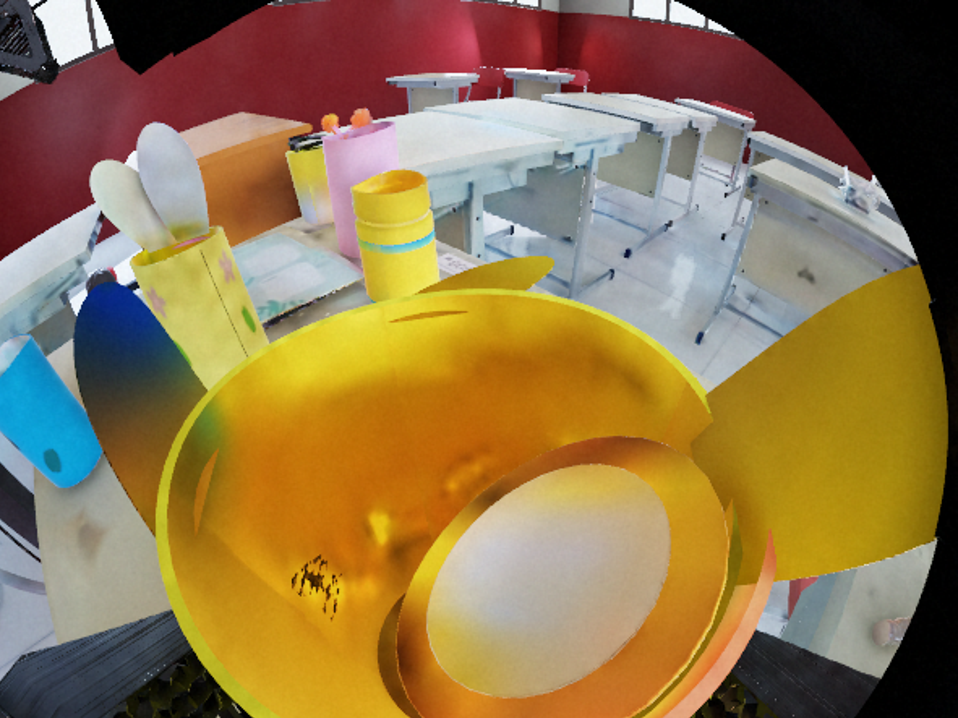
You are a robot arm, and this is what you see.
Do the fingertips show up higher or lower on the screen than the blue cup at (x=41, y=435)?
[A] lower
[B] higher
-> [A]
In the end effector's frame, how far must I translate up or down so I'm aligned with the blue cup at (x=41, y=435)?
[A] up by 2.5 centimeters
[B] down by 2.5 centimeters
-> [B]
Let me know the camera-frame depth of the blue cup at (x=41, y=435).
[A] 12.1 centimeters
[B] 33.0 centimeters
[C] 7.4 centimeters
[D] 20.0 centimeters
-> [D]
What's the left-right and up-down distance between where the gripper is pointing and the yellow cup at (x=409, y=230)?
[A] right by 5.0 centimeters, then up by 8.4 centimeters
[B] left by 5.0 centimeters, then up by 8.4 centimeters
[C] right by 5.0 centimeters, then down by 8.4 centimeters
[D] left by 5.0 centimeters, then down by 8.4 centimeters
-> [B]
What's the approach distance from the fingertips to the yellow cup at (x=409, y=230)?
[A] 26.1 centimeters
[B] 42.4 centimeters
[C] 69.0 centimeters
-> [A]
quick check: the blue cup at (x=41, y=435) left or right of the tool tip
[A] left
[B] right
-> [A]
